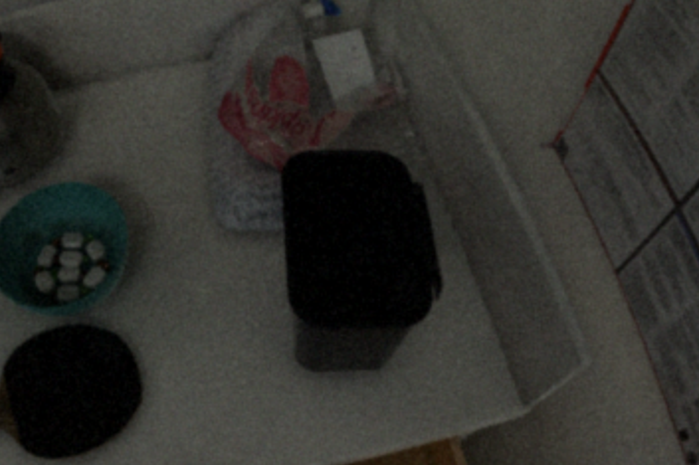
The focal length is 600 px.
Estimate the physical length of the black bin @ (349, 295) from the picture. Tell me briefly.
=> Best guess, 0.225 m.
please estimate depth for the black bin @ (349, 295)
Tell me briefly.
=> 0.689 m, roughly.
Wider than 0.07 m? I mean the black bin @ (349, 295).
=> yes
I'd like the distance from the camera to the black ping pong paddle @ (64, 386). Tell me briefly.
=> Somewhere near 0.623 m.
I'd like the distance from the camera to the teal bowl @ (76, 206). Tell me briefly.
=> I'd estimate 0.704 m.
